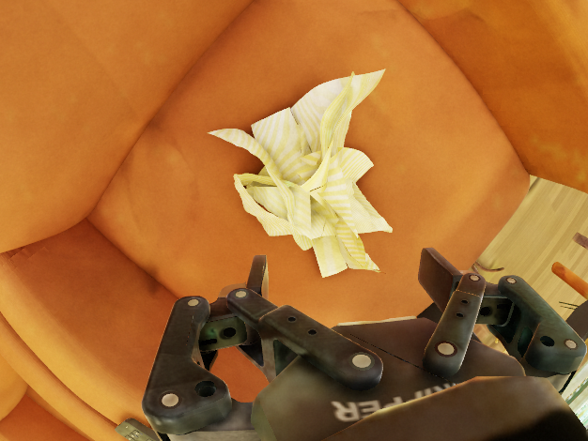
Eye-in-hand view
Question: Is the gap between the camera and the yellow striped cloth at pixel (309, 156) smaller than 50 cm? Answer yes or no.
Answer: yes

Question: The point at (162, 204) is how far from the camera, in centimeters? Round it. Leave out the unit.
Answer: 38

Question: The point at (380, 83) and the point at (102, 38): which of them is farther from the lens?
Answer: point at (380, 83)

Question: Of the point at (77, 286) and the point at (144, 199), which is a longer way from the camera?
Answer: point at (144, 199)

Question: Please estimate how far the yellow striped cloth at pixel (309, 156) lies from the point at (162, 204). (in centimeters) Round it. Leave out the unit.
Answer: 21

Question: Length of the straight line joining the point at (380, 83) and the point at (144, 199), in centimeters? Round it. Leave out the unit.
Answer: 35

